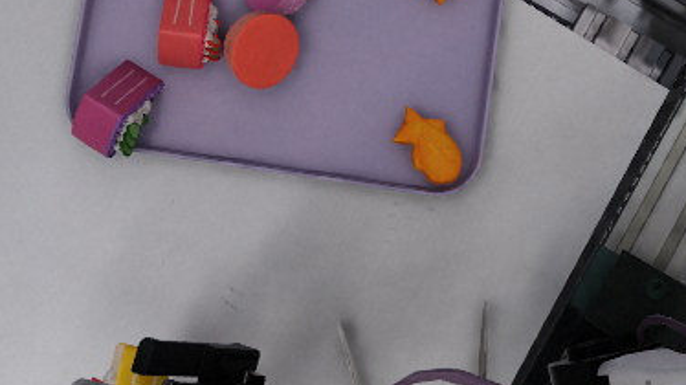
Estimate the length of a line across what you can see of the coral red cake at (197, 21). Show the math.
Physical size: about 4.4 cm
Endpoints: (161, 17), (219, 24)
Size in the image = sqrt((219 - 161)^2 + (24 - 17)^2) = 58 px
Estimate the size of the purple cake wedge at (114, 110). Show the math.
Physical size: about 7.4 cm
Endpoints: (93, 150), (138, 66)
Size in the image = sqrt((138 - 93)^2 + (150 - 66)^2) = 95 px
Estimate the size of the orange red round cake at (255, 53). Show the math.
Physical size: about 5.8 cm
Endpoints: (234, 75), (289, 20)
Size in the image = sqrt((289 - 234)^2 + (75 - 20)^2) = 78 px
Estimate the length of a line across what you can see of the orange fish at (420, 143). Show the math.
Physical size: about 5.3 cm
Endpoints: (396, 134), (461, 161)
Size in the image = sqrt((461 - 396)^2 + (161 - 134)^2) = 70 px
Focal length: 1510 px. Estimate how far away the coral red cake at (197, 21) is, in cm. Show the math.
Distance = focal length * physical size / size in the image = 1510 * 4.4 / 58 = 114.6 cm
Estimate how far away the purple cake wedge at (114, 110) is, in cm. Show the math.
Distance = focal length * physical size / size in the image = 1510 * 7.4 / 95 = 117.6 cm
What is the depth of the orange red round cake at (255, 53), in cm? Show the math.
Distance = focal length * physical size / size in the image = 1510 * 5.8 / 78 = 112.3 cm
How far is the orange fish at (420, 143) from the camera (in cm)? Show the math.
Distance = focal length * physical size / size in the image = 1510 * 5.3 / 70 = 114.3 cm
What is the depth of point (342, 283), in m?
1.123
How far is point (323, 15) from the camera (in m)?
1.145
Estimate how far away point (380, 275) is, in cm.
112.6
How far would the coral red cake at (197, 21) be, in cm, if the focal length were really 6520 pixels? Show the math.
Distance = focal length * physical size / size in the image = 6520 * 4.4 / 58 = 494.6 cm
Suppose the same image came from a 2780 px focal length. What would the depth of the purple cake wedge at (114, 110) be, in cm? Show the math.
Distance = focal length * physical size / size in the image = 2780 * 7.4 / 95 = 216.5 cm
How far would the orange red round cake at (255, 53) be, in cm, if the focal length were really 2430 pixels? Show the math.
Distance = focal length * physical size / size in the image = 2430 * 5.8 / 78 = 180.7 cm
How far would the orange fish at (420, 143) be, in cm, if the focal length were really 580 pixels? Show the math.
Distance = focal length * physical size / size in the image = 580 * 5.3 / 70 = 43.9 cm
